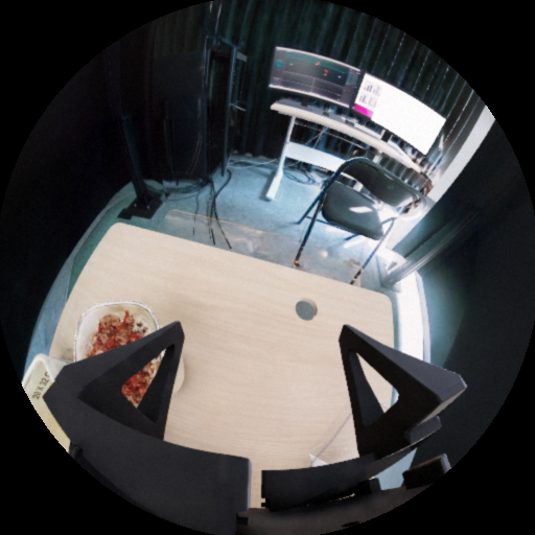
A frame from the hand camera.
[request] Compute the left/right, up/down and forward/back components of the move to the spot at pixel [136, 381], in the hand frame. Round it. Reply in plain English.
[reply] It's 16 cm left, 11 cm down and 1 cm forward.
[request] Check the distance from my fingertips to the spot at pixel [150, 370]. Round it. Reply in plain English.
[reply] Roughly 17 cm.
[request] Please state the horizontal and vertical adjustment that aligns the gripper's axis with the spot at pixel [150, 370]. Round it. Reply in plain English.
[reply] In gripper coordinates, pointing the fingers straight at the spot at pixel [150, 370] calls for a shift of 13 cm left and 10 cm down.
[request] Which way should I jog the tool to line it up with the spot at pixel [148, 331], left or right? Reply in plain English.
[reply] Left, no doubt.
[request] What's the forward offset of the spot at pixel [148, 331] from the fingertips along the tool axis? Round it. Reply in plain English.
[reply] Roughly 7 cm.
